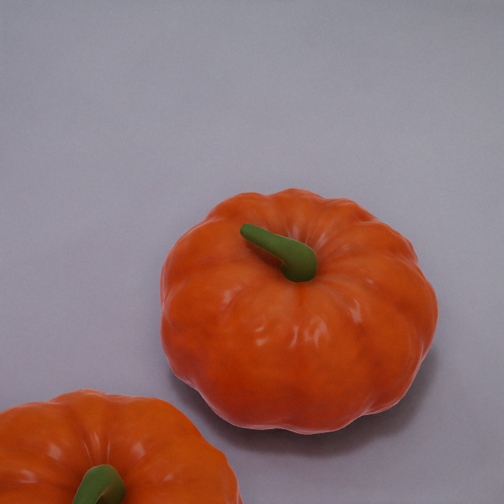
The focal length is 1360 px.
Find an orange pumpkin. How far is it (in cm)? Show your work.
Position in the image: (292, 344)
Endpoints: (161, 311), (438, 311)
Span in the image = 438 - 161 = 277 px
Actual span ≈ 8.3 cm
Depth = focal length · actual span / span in the image = 1360 · 8.3 / 277 = 40.8 cm
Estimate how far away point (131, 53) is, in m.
0.55
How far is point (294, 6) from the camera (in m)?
0.57
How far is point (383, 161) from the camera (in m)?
0.51
